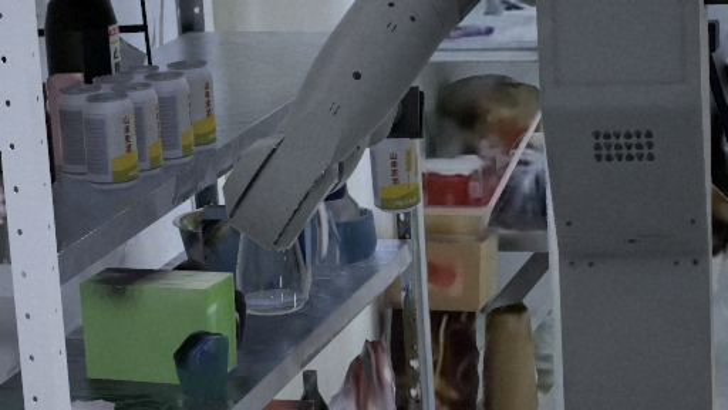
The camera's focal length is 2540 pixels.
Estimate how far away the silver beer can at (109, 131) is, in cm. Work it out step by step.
Actual size ≈ 12.8 cm
Edge pixels: (106, 92), (114, 189)
Size in pixels = √((114 − 106)² + (189 − 92)²) = 97 px
Depth = focal length × actual size ÷ size in pixels = 2540 × 12.8 ÷ 97 = 335.2 cm
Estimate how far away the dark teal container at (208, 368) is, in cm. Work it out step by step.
Actual size ≈ 9.5 cm
Edge pixels: (199, 398), (202, 330)
Size in pixels = √((202 − 199)² + (398 − 330)²) = 68 px
Depth = focal length × actual size ÷ size in pixels = 2540 × 9.5 ÷ 68 = 354.9 cm
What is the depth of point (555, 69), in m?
2.90
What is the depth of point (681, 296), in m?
3.12
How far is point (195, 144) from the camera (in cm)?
343.2
